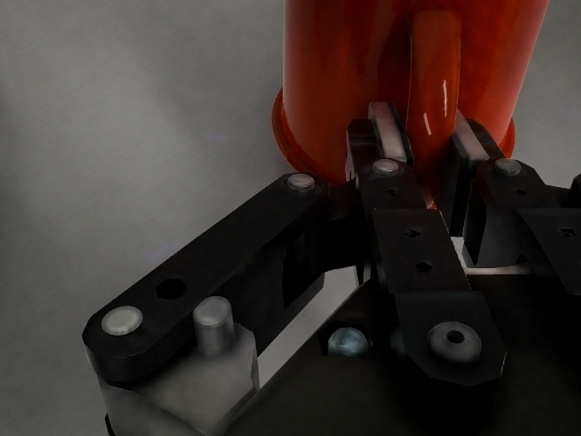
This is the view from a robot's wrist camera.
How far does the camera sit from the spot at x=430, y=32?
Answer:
0.138 m
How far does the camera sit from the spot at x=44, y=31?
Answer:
0.281 m
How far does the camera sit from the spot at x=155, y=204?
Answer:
0.265 m
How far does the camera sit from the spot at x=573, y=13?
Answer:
0.288 m
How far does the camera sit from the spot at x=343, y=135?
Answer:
0.182 m
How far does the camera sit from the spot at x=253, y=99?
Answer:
0.276 m
